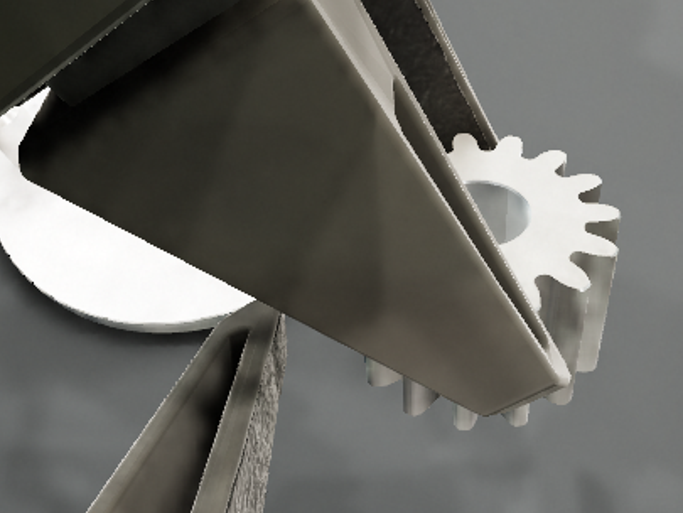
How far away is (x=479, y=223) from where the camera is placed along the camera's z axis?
0.09m

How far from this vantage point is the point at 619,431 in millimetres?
220

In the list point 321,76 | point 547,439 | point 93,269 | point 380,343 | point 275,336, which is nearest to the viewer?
point 321,76

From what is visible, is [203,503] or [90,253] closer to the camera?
[203,503]

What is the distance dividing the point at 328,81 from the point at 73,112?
20 mm

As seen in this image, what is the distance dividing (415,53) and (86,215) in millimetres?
171

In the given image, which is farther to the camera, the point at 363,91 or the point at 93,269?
the point at 93,269

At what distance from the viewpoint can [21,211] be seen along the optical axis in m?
0.27

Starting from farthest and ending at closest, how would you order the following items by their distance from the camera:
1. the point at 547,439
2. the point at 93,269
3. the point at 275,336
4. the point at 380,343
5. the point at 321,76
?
the point at 93,269, the point at 547,439, the point at 275,336, the point at 380,343, the point at 321,76

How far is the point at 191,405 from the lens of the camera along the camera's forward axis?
3.90 inches

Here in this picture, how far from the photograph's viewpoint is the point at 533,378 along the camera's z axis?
97 millimetres

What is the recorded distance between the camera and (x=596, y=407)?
22.4cm

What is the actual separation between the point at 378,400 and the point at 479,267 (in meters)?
0.16

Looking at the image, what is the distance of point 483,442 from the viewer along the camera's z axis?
0.23m

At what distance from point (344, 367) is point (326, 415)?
15mm

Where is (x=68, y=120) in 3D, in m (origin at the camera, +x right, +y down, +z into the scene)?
(-0.021, -0.010, 0.063)

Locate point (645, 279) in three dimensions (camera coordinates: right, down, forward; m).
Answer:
(0.092, 0.007, 0.238)

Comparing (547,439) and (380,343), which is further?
(547,439)

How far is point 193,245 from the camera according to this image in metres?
0.07

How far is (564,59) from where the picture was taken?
0.28 meters

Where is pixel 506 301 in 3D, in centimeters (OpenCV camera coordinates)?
(1.8, 0.5, 8.5)

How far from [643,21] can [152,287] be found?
7.58 inches
